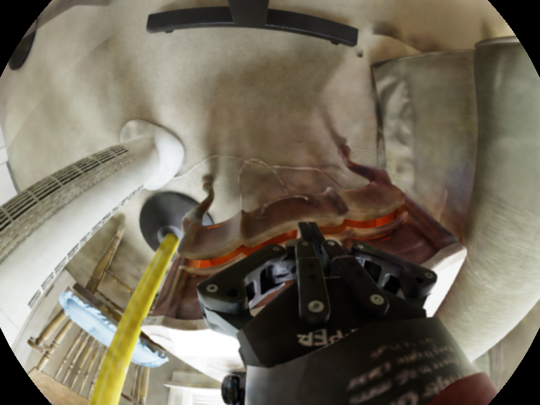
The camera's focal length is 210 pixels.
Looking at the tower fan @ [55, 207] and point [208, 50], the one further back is point [208, 50].
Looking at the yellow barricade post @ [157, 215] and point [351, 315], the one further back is the yellow barricade post @ [157, 215].
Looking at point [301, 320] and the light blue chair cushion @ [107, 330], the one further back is the light blue chair cushion @ [107, 330].
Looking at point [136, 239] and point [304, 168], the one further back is point [136, 239].
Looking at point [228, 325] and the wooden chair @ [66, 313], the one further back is the wooden chair @ [66, 313].
